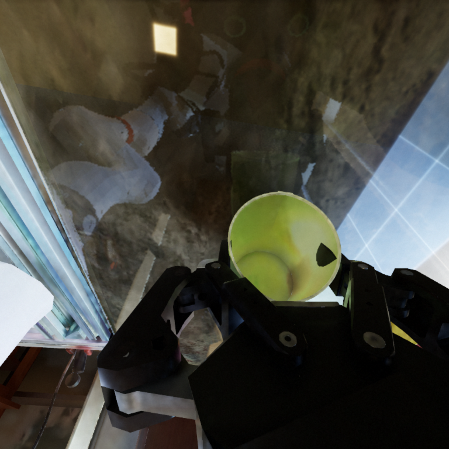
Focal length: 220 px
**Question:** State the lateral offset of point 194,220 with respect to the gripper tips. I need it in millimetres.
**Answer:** 64 millimetres to the left

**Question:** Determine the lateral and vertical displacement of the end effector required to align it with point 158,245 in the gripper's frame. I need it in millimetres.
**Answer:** 104 millimetres to the left, then 22 millimetres down

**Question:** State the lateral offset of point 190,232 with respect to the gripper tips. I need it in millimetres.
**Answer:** 69 millimetres to the left

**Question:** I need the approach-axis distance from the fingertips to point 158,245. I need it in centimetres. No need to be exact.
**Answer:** 5 centimetres

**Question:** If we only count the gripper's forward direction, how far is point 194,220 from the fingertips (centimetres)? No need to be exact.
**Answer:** 4 centimetres

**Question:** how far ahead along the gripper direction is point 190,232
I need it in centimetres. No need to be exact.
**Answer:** 4 centimetres

